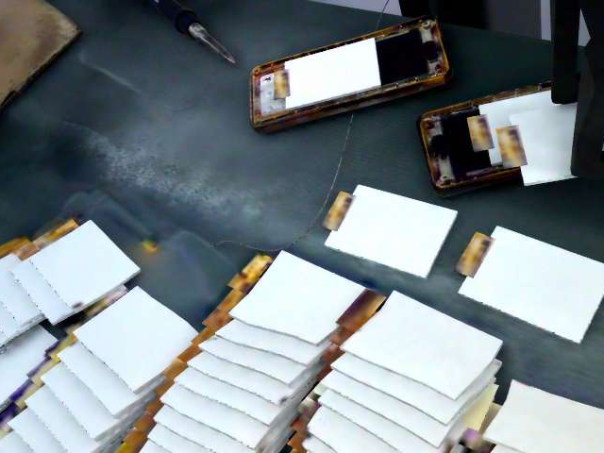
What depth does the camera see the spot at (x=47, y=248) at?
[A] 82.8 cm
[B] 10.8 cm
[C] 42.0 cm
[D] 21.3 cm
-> C
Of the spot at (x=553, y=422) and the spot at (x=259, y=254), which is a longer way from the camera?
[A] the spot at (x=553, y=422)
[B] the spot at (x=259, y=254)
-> B
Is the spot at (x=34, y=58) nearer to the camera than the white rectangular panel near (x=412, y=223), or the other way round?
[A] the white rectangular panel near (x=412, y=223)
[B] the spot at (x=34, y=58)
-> A
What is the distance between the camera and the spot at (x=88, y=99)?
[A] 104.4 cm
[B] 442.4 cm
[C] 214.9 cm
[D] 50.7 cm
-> D
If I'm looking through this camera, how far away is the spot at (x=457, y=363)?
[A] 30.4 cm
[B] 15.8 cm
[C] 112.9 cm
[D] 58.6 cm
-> A
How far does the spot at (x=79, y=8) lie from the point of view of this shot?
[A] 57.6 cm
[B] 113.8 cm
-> A
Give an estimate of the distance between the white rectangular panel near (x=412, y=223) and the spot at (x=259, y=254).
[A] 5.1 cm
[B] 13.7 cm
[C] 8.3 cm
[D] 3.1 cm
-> C
